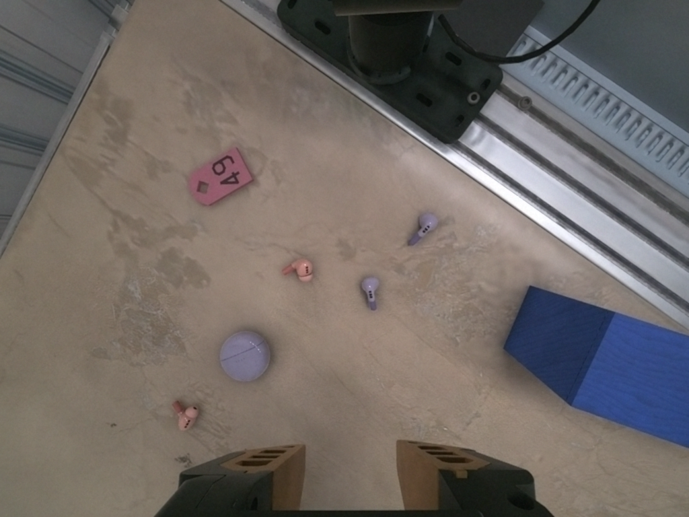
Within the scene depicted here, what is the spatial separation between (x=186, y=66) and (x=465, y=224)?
1.031ft

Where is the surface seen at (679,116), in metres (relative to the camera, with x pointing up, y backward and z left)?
(0.121, -0.215, -0.284)

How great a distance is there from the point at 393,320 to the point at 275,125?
22.6 cm

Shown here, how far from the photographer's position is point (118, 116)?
26.3cm

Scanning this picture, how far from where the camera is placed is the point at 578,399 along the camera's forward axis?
0.528ft

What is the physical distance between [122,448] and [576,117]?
58.7 centimetres

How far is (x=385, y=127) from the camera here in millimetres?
238

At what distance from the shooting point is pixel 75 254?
0.28 m

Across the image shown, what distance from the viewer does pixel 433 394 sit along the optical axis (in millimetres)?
256

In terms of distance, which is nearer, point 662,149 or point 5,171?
point 662,149

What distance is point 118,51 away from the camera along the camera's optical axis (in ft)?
0.84

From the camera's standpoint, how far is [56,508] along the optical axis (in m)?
0.32

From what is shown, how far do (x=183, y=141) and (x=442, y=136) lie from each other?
0.25m

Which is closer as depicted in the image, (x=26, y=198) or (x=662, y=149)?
(x=662, y=149)

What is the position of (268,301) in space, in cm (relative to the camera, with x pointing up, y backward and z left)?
(-4.5, -26.5, 7.9)

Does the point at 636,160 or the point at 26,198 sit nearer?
the point at 636,160

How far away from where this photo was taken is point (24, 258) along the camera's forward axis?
0.948 feet
